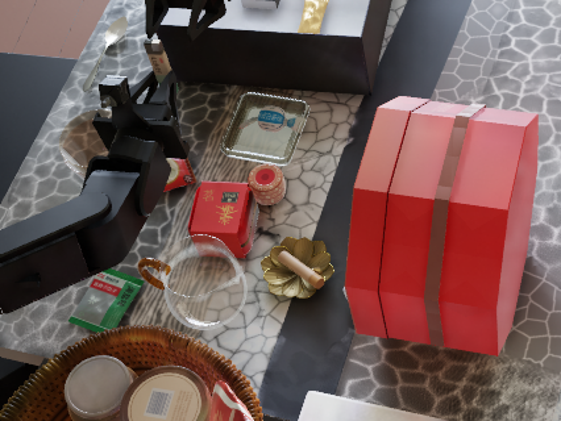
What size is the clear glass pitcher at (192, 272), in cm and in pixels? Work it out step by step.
True span: about 11.3 cm
Edges: (171, 246), (231, 320)
Span in pixels = sqrt((231 - 171)^2 + (320 - 246)^2) = 95 px
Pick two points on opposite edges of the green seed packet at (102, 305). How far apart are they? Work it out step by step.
True span: about 8.4 cm
Edges: (89, 329), (123, 272)
Span in pixels = sqrt((123 - 89)^2 + (329 - 272)^2) = 66 px
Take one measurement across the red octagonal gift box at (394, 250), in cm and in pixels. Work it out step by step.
True span: about 26.8 cm
Edges: (380, 337), (419, 98)
Span in pixels = sqrt((419 - 380)^2 + (337 - 98)^2) = 242 px
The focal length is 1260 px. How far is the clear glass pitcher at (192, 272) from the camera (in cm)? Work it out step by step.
Distance from the camera = focal length * true span / span in pixels = 1260 * 11.3 / 95 = 149.9 cm
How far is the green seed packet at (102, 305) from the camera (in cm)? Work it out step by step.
Distance from the camera = focal length * true span / span in pixels = 1260 * 8.4 / 66 = 160.4 cm
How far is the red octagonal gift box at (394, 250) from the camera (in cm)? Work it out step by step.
Distance from the camera = focal length * true span / span in pixels = 1260 * 26.8 / 242 = 139.5 cm
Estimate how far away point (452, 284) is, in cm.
129.6
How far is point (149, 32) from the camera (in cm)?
149.8
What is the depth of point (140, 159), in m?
1.407
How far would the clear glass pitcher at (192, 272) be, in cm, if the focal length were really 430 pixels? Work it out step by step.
Distance from the camera = focal length * true span / span in pixels = 430 * 11.3 / 95 = 51.1 cm
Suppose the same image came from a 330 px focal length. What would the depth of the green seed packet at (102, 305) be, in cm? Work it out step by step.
Distance from the camera = focal length * true span / span in pixels = 330 * 8.4 / 66 = 42.0 cm
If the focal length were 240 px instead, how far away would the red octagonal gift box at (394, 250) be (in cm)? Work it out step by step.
Distance from the camera = focal length * true span / span in pixels = 240 * 26.8 / 242 = 26.6 cm
